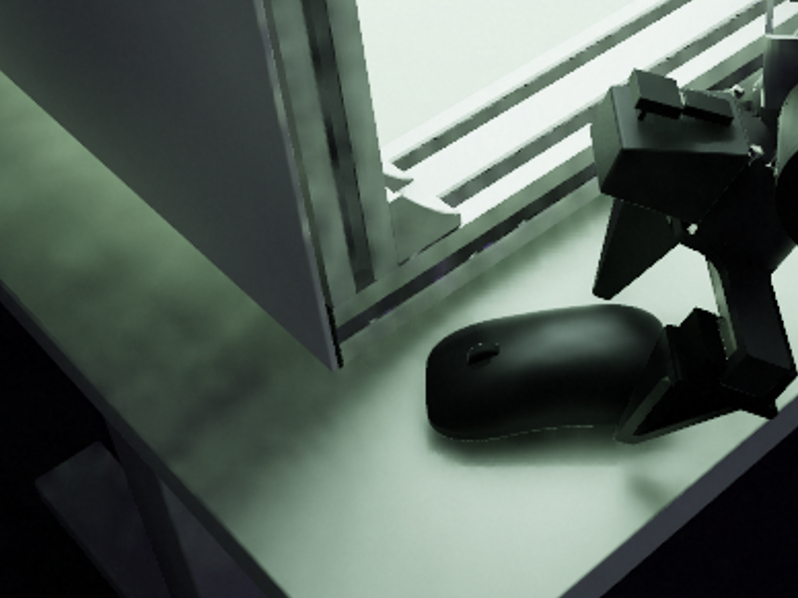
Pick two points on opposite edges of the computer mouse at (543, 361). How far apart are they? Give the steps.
True span ≈ 5.7 cm
Edge pixels: (537, 310), (552, 429)
Span in the image = √((552 − 537)² + (429 − 310)²) = 120 px
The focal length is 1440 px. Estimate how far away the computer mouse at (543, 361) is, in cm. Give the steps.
Distance from the camera = focal length × true span / span in the image = 1440 × 5.7 / 120 = 68.4 cm
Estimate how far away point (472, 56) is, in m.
0.90
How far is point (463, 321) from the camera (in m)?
0.72
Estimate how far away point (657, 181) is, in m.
0.58
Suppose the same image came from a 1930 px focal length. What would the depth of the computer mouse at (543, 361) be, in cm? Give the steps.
Distance from the camera = focal length × true span / span in the image = 1930 × 5.7 / 120 = 91.7 cm
